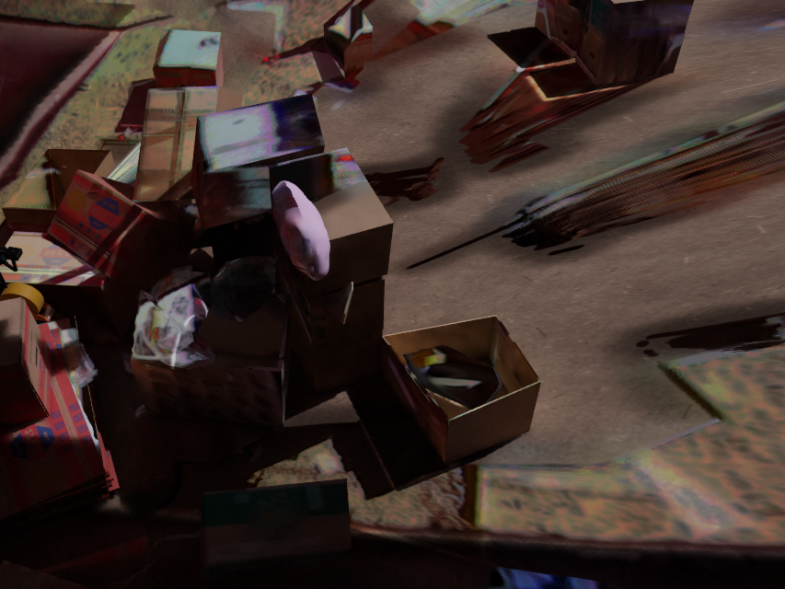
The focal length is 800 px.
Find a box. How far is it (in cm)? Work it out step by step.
Pixel: (236, 148)
Edge pixels: (191, 175), (323, 142)
Size in pixels = sqrt((323 - 191)^2 + (175 - 142)^2) = 136 px
True size: about 47.7 cm
Depth = focal length * true size / size in pixels = 800 * 47.7 / 136 = 280.6 cm
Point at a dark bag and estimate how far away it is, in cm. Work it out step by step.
Pixel: (239, 285)
Edge pixels: (243, 257), (243, 320)
Size in pixels = 320 - 257 = 63 px
True size: about 22.8 cm
Depth = focal length * true size / size in pixels = 800 * 22.8 / 63 = 289.5 cm
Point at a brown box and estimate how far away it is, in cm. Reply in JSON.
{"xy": [353, 225], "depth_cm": 246.1}
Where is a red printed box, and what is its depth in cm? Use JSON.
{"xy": [144, 236], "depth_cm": 280.7}
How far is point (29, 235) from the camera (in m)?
2.979
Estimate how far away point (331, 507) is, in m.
2.300
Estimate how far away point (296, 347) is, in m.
2.969
